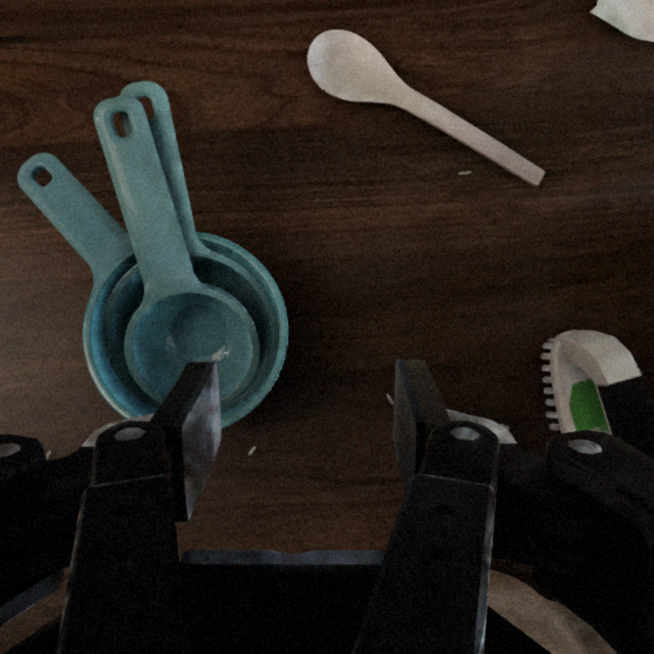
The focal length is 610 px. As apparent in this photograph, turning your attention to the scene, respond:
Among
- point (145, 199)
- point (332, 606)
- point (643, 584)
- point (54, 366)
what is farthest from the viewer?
point (54, 366)

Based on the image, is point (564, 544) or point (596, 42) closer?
point (564, 544)

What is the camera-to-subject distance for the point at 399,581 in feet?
0.212

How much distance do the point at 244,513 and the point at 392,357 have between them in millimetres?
115

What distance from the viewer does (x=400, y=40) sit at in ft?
1.143

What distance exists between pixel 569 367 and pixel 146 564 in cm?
27.6

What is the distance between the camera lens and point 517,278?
33.7cm

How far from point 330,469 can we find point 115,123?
8.91 inches

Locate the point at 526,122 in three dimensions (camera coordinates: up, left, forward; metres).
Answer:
(0.116, -0.113, 0.345)

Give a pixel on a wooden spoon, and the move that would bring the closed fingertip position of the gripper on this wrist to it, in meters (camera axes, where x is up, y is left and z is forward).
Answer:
(356, 63), offset (0.166, -0.022, 0.189)

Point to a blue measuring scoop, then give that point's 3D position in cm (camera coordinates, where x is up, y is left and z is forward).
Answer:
(171, 319), at (0.4, 7.9, 31.0)

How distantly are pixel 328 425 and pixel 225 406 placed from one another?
0.199 ft

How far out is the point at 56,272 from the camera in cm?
33.5

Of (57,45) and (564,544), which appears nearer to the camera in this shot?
(564,544)

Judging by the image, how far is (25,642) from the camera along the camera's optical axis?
67 mm

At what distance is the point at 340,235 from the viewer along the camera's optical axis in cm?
33.8

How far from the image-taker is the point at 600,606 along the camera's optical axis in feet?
0.318

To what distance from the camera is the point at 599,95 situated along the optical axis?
347 millimetres

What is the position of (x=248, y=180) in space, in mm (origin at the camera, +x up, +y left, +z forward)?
(82, 44, 340)
